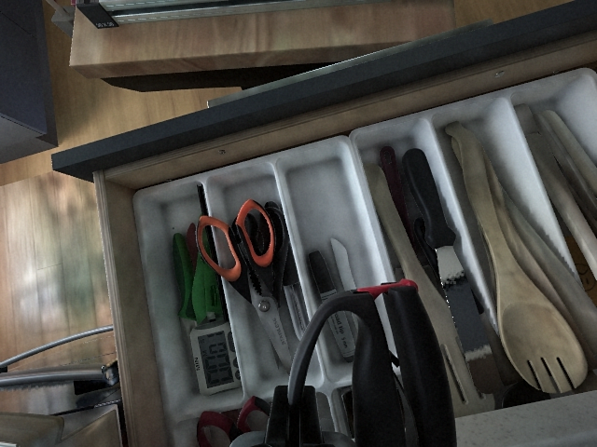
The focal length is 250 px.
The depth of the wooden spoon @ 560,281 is 0.26 m.
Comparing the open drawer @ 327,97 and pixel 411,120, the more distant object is pixel 411,120.
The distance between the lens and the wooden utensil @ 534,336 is 0.25 m.
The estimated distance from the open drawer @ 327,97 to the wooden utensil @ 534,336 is 0.32 m.
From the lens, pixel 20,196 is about 1.25 m away.
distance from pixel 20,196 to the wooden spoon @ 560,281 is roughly 1.96 m
